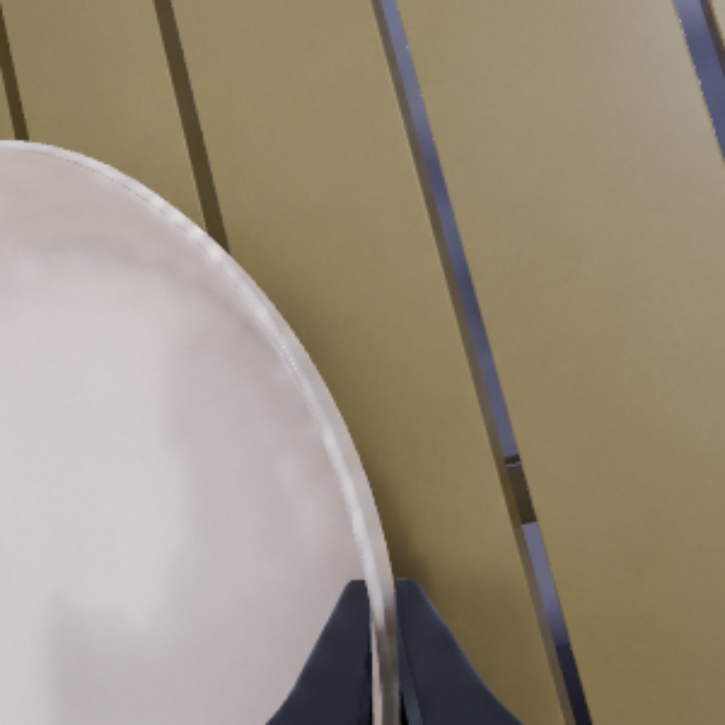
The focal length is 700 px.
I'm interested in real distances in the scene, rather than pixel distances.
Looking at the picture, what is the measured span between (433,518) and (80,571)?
0.079 metres

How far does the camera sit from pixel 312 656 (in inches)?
3.04

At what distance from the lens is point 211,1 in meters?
0.180

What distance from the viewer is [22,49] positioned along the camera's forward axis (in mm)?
208

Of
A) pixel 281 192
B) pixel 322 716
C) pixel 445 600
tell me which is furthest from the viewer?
pixel 281 192

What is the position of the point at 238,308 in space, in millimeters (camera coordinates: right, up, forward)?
(-23, 10, 131)

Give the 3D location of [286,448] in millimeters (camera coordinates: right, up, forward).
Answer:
(-14, -16, 130)

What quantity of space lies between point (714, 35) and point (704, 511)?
0.290 ft

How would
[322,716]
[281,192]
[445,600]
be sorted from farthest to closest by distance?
1. [281,192]
2. [445,600]
3. [322,716]

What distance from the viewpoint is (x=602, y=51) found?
14.0 centimetres

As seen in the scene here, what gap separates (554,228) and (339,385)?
0.056 meters

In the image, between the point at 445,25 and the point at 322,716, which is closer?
the point at 322,716

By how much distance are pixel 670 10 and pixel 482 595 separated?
118 mm

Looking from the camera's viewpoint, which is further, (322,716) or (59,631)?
(59,631)

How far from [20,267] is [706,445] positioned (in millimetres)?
150

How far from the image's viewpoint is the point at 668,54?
0.443ft

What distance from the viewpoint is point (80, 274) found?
15.5 cm

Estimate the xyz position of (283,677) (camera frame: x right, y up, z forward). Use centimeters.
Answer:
(-1.5, -5.9, 12.8)

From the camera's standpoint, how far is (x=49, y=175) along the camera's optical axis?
5.24 inches

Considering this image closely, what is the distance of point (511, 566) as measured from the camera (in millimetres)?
141

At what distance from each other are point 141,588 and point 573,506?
3.56 inches

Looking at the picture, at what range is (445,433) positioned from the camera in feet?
0.486
